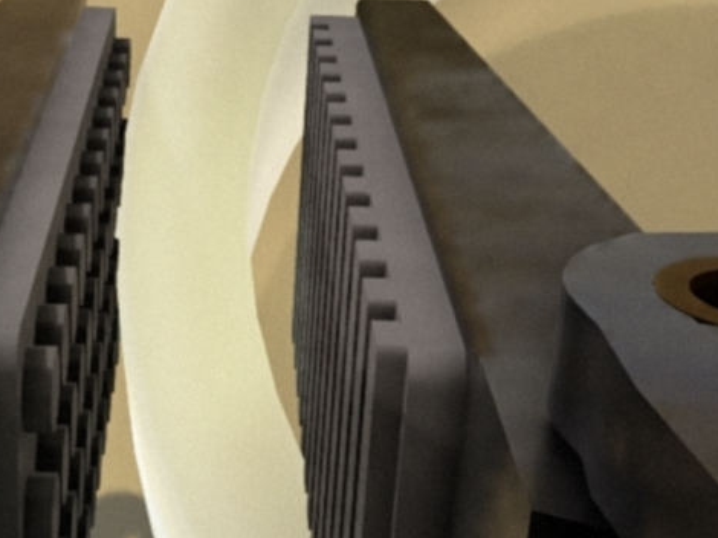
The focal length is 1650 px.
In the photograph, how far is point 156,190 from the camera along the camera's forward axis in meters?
0.100

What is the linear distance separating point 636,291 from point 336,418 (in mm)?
27

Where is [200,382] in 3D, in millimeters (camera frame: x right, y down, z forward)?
(-9, 7, 95)

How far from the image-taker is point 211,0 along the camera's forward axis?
105mm

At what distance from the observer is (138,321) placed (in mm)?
96

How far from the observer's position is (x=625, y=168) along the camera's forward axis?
14.3 cm

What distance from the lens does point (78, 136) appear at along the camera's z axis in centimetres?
7.8

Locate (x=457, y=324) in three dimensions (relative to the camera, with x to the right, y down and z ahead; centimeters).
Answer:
(0.3, 0.2, 5.9)

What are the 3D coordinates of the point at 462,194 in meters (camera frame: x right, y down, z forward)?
(0.004, -0.003, 0.069)

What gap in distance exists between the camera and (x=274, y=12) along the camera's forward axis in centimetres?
10.5

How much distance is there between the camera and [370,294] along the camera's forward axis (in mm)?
61

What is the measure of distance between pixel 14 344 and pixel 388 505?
14 mm

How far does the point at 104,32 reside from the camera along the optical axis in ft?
0.319

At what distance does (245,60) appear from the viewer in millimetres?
104
